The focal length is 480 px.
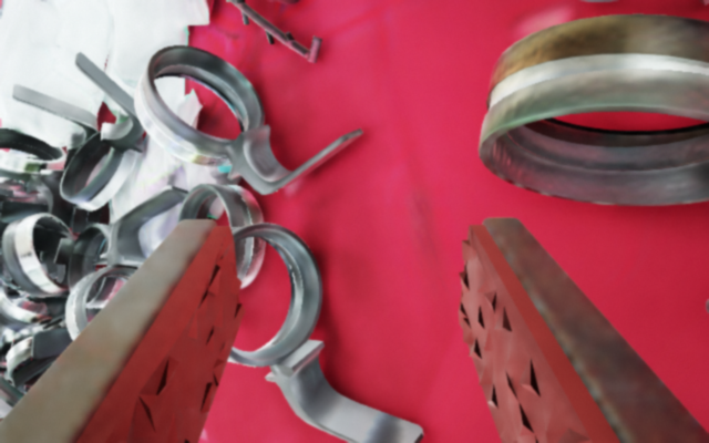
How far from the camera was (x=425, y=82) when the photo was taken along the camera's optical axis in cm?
22.0

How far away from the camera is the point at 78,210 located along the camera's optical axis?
451 millimetres

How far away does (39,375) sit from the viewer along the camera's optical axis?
493mm

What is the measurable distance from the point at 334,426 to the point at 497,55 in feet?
0.610

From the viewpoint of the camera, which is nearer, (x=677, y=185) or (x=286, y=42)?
(x=677, y=185)

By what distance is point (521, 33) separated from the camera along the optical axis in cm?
18.9

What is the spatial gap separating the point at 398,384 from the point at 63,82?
0.424 m

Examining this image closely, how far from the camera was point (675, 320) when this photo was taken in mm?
154

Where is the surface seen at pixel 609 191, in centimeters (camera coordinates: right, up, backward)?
(8.5, 1.0, -15.8)

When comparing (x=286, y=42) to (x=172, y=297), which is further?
(x=286, y=42)

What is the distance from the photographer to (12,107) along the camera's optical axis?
43.8cm

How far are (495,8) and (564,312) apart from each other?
18.2 centimetres

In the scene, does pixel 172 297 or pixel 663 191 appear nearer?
pixel 172 297

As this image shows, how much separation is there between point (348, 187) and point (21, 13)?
44.6 centimetres

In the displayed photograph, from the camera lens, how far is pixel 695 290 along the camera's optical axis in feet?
0.494

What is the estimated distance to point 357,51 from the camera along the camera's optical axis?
249 millimetres

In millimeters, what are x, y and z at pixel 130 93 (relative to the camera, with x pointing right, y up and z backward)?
(-192, 109, -407)
